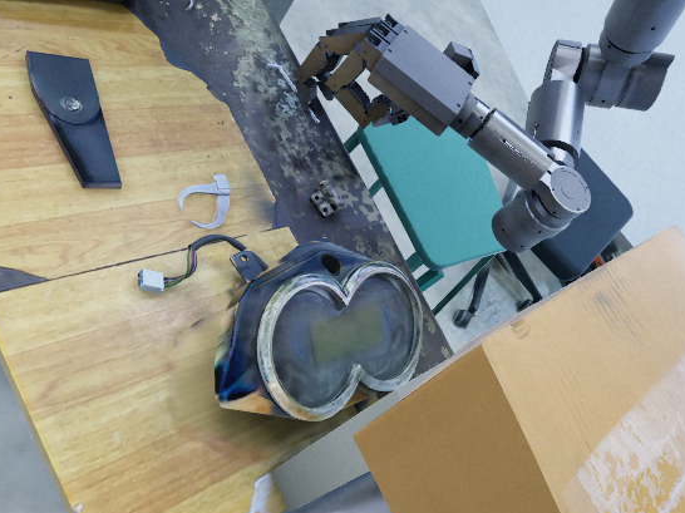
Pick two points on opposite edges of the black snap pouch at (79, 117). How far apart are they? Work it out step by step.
Actual size ≈ 5.3 cm
Endpoints: (49, 126), (102, 111)
Size in pixels = √((102 − 49)² + (126 − 111)²) = 55 px
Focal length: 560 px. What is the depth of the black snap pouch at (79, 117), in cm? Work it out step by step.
Distance = focal length × actual size ÷ size in pixels = 560 × 5.3 ÷ 55 = 54.0 cm
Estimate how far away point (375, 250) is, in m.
0.69
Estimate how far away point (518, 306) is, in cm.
228.5
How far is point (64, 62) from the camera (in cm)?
53.2
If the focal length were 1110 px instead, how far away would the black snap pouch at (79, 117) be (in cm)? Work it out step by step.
Distance = focal length × actual size ÷ size in pixels = 1110 × 5.3 ÷ 55 = 107.0 cm
